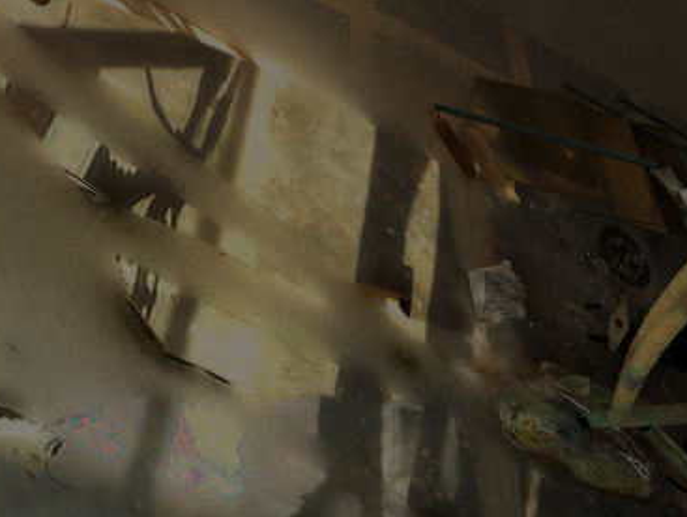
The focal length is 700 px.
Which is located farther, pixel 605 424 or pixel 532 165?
pixel 532 165

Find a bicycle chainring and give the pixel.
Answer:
[626,255]

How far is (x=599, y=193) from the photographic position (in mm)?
2322

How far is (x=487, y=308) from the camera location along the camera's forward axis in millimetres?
1747

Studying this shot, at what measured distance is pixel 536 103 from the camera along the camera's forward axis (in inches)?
94.07

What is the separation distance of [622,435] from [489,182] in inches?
30.97

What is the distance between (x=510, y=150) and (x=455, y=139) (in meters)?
0.242

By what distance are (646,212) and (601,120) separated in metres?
0.415

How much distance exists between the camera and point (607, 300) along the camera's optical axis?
6.719 ft

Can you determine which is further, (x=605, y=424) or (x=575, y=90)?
(x=575, y=90)

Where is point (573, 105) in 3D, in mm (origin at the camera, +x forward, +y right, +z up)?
(2517, 811, 531)

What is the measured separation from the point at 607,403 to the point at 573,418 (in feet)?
0.274

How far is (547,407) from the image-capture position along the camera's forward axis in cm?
156.2

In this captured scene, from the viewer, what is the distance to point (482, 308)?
5.681 feet

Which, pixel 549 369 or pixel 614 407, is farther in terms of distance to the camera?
pixel 549 369

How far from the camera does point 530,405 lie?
156.2 centimetres

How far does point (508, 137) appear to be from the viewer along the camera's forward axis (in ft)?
7.223

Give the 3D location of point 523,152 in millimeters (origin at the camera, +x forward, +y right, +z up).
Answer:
(2204, 559, 324)
